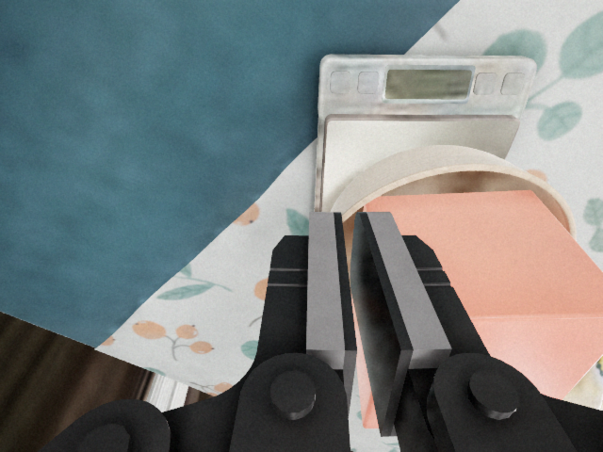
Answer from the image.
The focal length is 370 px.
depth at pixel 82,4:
16.9 cm
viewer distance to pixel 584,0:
16.6 cm
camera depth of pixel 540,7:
16.8 cm
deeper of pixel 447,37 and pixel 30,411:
Pixel 30,411
